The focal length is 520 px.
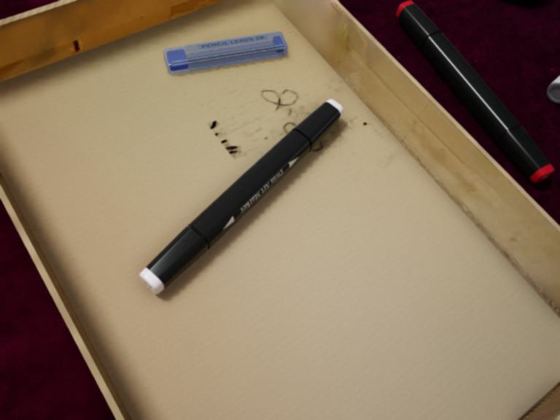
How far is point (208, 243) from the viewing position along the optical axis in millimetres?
256

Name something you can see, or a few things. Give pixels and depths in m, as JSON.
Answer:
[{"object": "black marker", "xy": [222, 212], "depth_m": 0.260}, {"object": "pencil lead case", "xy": [238, 47], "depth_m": 0.319}]

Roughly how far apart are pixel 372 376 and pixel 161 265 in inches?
4.42

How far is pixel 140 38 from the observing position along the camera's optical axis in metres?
0.324

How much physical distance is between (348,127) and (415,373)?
144 millimetres

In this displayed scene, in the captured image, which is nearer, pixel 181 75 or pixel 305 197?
pixel 305 197

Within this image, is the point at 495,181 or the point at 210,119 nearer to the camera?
the point at 495,181

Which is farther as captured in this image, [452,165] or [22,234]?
[452,165]

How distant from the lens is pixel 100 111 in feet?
0.970

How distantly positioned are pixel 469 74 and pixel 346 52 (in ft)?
0.260

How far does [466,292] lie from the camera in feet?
0.891

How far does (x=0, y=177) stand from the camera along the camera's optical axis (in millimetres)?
251

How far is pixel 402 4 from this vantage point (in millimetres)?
350

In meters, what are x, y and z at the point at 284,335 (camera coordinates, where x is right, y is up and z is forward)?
(0.002, -0.060, 0.250)

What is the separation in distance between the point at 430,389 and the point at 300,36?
22.7cm

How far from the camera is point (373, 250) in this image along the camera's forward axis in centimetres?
27.6

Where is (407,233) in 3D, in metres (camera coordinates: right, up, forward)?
(0.069, -0.013, 0.283)

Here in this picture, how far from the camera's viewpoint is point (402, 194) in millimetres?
294
